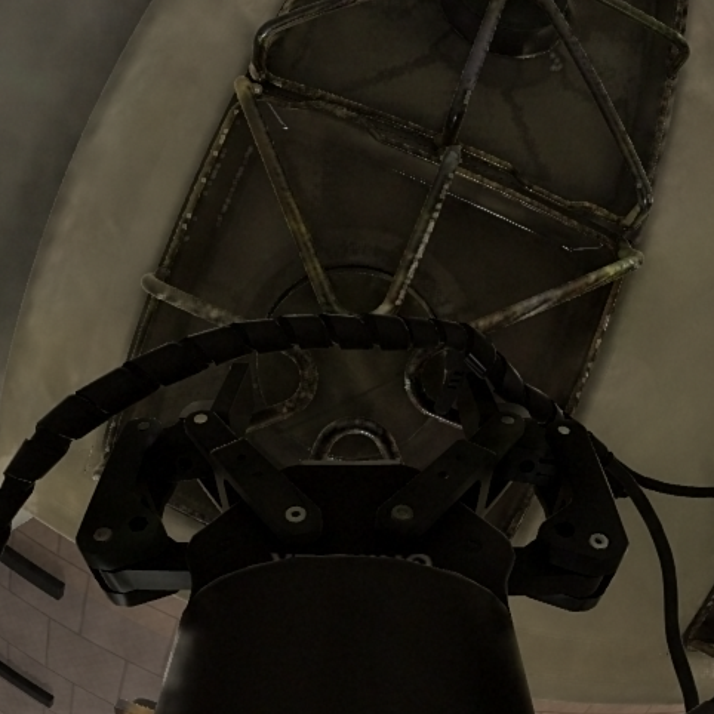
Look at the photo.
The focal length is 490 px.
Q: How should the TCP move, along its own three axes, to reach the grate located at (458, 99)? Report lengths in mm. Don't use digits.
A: right by forty-four millimetres; up by one hundred twelve millimetres; forward by thirty-one millimetres
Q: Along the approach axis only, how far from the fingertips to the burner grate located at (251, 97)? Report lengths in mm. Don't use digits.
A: thirty-one millimetres
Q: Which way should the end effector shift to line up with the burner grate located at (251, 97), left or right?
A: left
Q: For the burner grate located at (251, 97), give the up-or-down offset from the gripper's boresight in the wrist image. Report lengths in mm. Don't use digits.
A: up by one hundred fourteen millimetres
